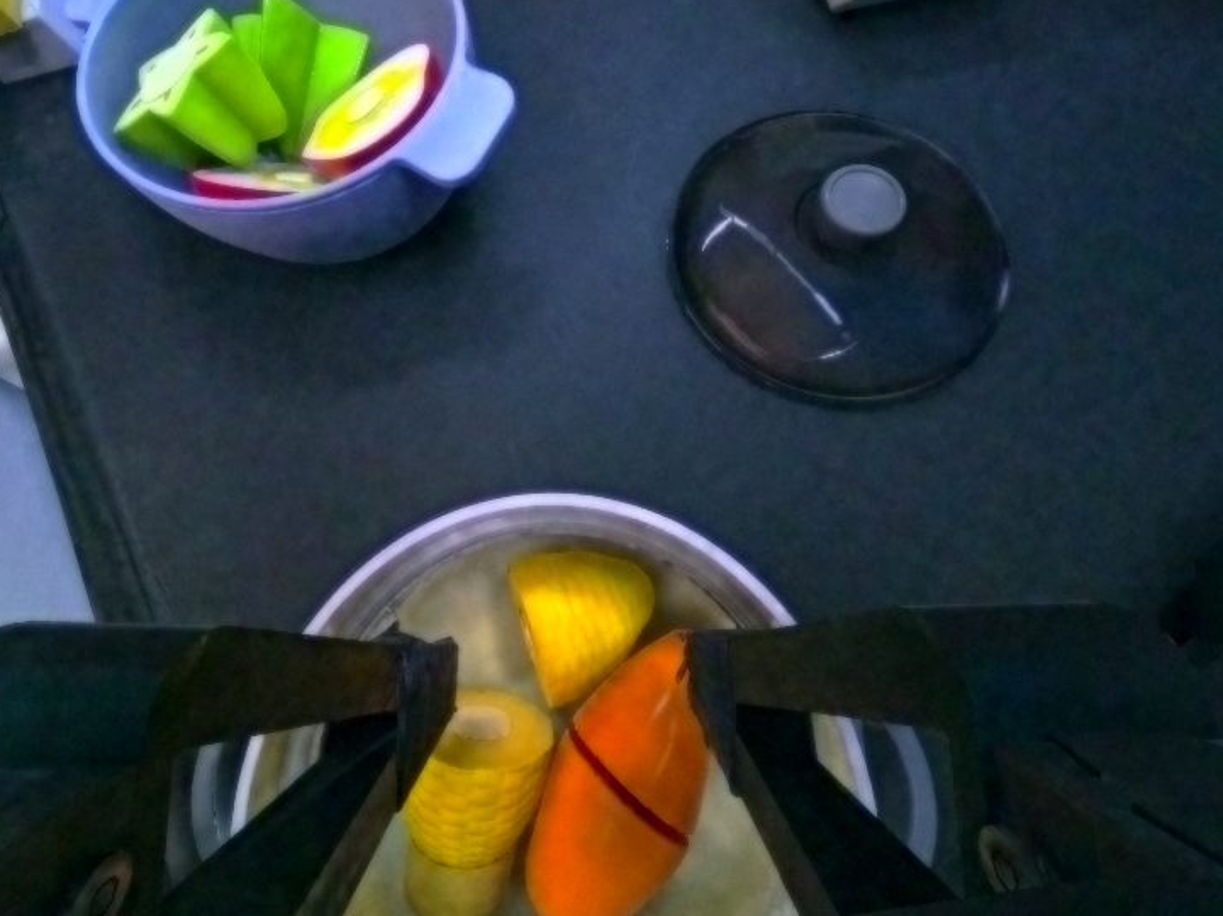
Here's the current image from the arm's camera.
Not the length, the width: how wide is the dark lid? I need it in millimeters. Leave out the unit.
=> 117
What's the distance to the dark lid from the camera position? I need it in millimeters. Leave out the unit.
=> 177
